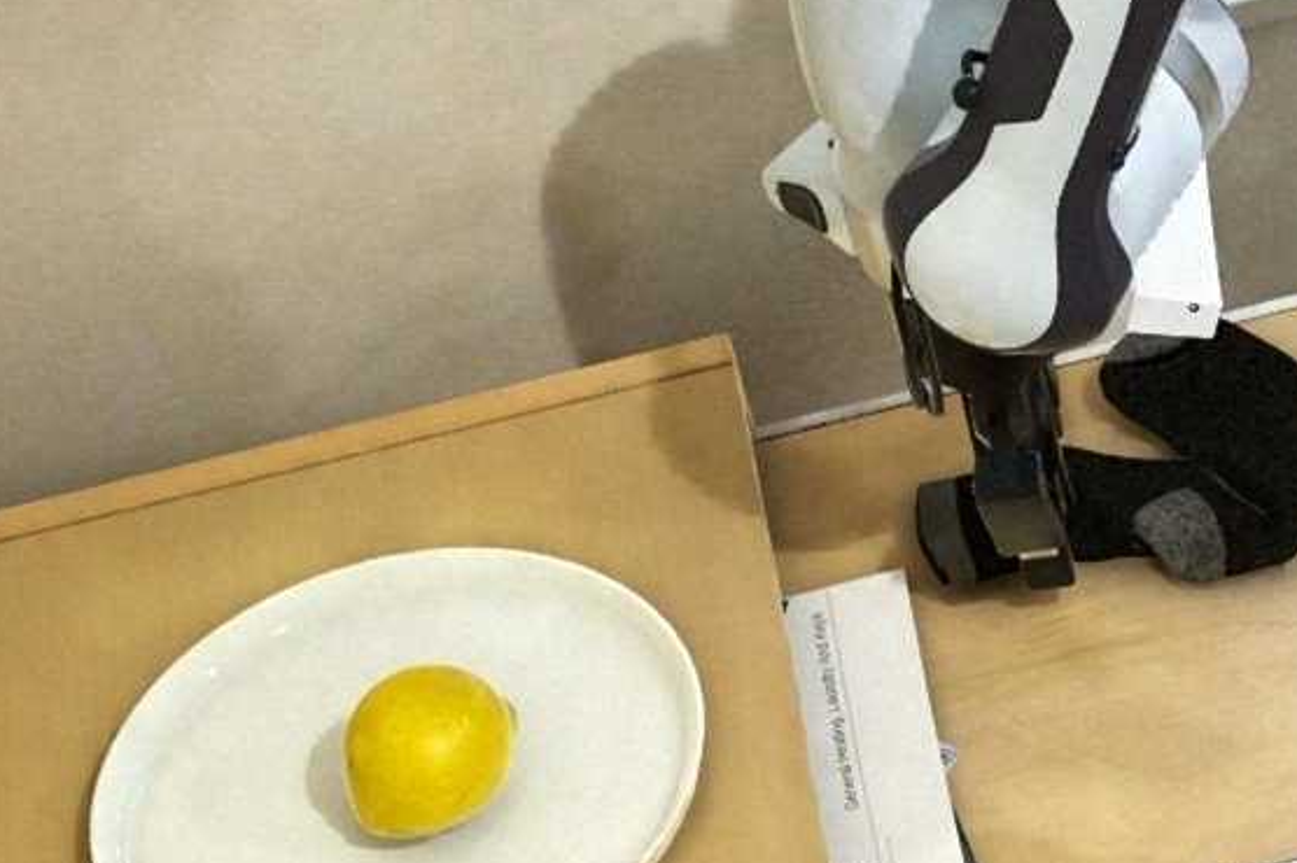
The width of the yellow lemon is 0.07 metres.
